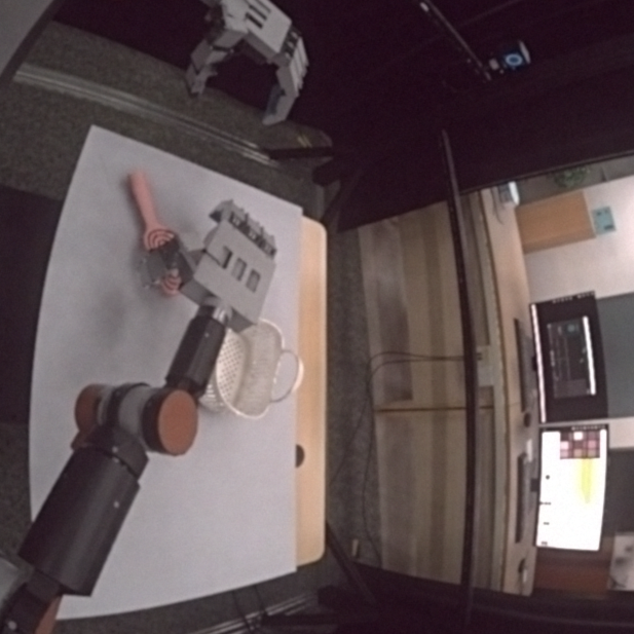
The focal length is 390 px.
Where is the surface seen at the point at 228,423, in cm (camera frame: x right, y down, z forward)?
(-15.7, 18.9, 66.0)

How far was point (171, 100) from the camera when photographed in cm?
143.1

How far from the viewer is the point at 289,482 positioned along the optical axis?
2.386 ft

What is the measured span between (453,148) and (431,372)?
1047 millimetres

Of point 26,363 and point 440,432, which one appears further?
point 440,432

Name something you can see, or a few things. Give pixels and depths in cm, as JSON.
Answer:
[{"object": "pink hairbrush", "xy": [146, 211], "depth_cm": 58.3}, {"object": "white plastic basket", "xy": [247, 337], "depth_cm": 70.2}]

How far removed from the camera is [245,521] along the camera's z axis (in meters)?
0.640

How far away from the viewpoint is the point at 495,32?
119.8 cm

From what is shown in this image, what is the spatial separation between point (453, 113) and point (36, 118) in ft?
5.186

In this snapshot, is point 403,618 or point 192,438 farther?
point 403,618

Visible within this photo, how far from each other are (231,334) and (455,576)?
5.615ft

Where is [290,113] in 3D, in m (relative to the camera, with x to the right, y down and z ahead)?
(-0.133, -1.022, 1.773)

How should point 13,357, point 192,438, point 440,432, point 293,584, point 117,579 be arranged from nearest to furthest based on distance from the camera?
point 192,438 < point 117,579 < point 13,357 < point 293,584 < point 440,432

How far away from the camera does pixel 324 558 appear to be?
154.7cm

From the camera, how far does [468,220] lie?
5.696 ft

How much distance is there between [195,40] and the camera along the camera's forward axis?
1.261 meters

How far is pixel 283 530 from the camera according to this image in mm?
693

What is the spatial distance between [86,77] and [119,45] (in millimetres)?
263
